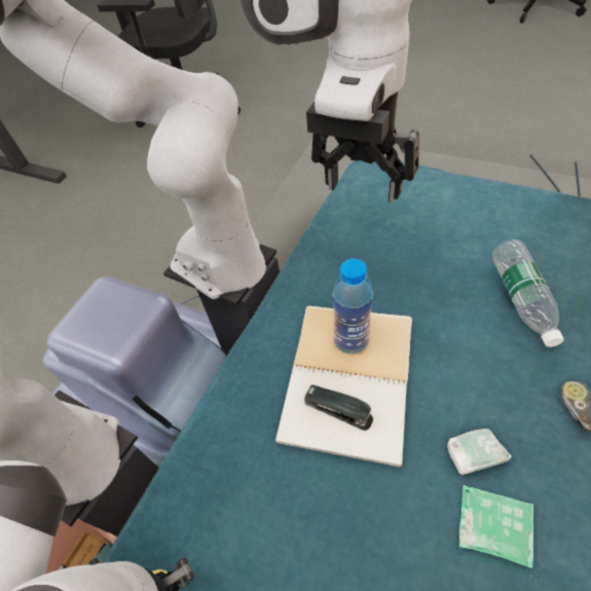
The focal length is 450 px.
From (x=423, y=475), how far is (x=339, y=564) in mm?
190

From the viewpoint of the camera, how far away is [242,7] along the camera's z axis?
49.2 cm

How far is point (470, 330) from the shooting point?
34.08 inches

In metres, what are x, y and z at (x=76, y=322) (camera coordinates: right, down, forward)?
(-0.459, 0.057, 0.924)

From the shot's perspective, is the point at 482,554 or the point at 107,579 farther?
the point at 482,554

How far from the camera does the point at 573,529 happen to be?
0.639 meters

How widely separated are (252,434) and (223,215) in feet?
1.307

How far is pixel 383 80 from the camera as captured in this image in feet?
1.633

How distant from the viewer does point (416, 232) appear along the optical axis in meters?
1.041

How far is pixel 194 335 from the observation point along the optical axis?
1089mm

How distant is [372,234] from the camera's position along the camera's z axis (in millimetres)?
1049

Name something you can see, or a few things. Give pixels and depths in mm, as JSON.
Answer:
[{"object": "blue capped bottle", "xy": [347, 319], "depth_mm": 757}, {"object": "green flat packet", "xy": [504, 538], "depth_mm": 632}, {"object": "notebook", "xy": [381, 357], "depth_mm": 840}, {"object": "black stapler", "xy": [342, 404], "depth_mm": 732}]

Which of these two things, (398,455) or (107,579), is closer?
(107,579)

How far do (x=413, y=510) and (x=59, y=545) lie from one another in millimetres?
1049

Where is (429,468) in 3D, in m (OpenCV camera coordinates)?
(0.216, 0.280, 0.710)

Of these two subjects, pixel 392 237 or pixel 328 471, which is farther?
pixel 392 237

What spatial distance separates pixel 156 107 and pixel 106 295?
420mm

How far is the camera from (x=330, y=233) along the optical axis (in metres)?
1.064
